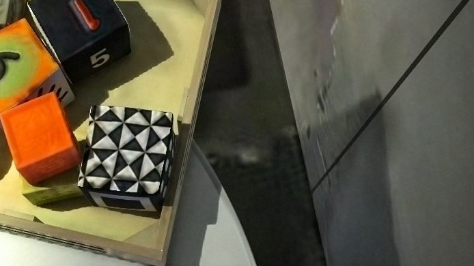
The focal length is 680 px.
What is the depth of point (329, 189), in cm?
153.1
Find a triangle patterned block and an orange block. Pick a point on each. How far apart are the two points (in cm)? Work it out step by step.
Triangle patterned block: at (125, 138), depth ≈ 62.0 cm
Orange block: at (52, 139), depth ≈ 59.9 cm
Offset across the image ≈ 6.3 cm
Depth offset = 62.0 - 59.9 = 2.1 cm
Total distance = sqrt(offset across the image^2 + depth offset^2) = sqrt(6.3^2 + 2.1^2) = 6.6 cm
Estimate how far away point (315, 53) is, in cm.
148.6
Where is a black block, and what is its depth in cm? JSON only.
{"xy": [87, 11], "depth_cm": 67.0}
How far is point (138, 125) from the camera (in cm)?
62.4
